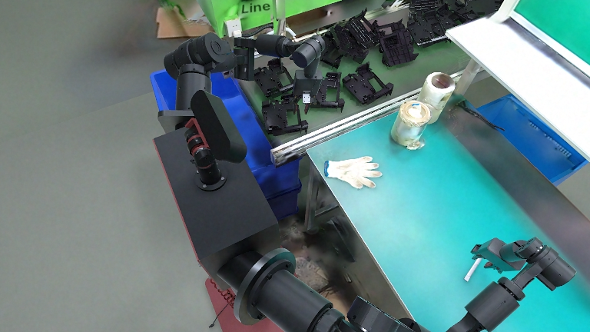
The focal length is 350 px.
the point at (74, 203) distance to camera ... 7.1 feet
distance camera to the point at (314, 230) ... 6.9 feet
the wrapped film roll at (408, 132) distance from viewpoint ... 4.5 feet
camera-to-point at (180, 197) distance ... 2.3 feet
closest to lens, the point at (108, 209) or the white work glove at (355, 170) ... The white work glove at (355, 170)
the point at (471, 87) depth value ... 9.0 feet
the point at (142, 156) z-depth ... 7.7 feet
the point at (74, 189) depth ... 7.3 feet
